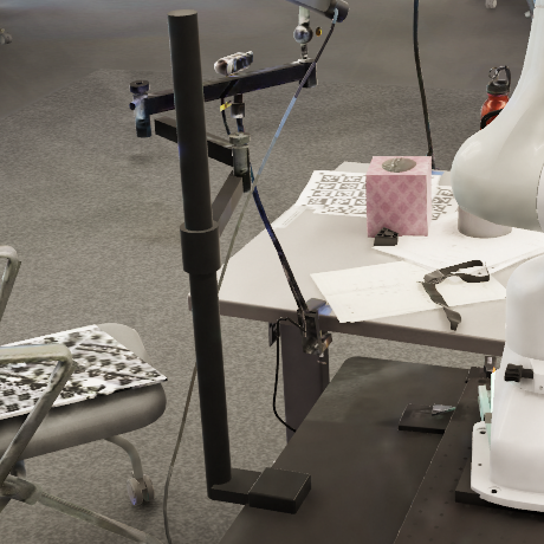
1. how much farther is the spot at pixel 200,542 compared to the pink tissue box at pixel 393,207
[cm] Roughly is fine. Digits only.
42
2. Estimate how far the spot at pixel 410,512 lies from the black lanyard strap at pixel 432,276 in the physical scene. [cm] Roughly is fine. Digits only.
80
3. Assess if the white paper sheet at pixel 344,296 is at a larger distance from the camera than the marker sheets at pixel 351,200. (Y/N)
N
